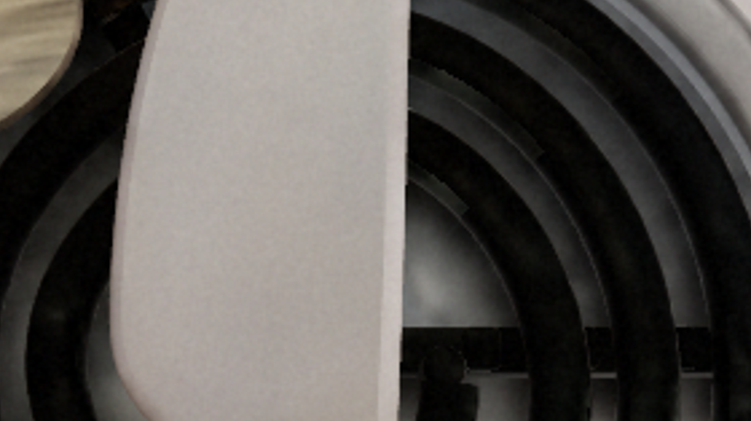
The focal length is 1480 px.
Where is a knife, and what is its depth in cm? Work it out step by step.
Pixel: (229, 71)
Opposite edges: (112, 256), (404, 237)
Size in pixels = √((404 - 112)² + (256 - 237)²) = 293 px
Actual size ≈ 2.6 cm
Distance = focal length · actual size / size in pixels = 1480 · 2.6 / 293 = 13.1 cm
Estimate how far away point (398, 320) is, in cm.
12.1
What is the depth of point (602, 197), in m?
0.166
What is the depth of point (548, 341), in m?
0.163
